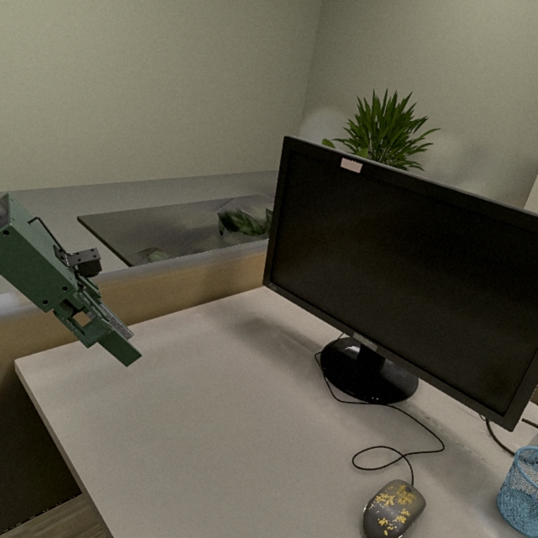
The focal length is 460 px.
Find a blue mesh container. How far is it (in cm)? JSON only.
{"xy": [517, 519], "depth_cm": 68.4}
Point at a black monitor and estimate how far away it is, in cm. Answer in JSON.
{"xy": [457, 249], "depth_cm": 72.3}
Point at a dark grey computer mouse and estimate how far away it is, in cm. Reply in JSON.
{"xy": [371, 523], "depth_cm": 62.2}
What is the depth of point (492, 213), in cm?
66.9
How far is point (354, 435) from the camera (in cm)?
79.3
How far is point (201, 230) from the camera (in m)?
1.790
